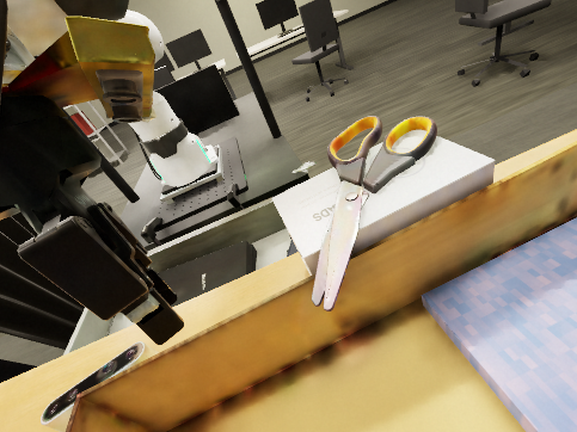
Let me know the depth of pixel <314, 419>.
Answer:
Approx. 181 mm
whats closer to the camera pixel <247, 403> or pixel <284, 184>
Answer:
Pixel <247, 403>
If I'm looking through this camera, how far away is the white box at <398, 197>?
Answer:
Approx. 178 mm
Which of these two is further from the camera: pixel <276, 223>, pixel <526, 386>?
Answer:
Pixel <276, 223>
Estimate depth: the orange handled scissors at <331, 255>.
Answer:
Approx. 157 mm
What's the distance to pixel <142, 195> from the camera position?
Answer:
Approx. 1034 mm
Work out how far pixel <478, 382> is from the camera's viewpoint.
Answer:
Approx. 163 mm
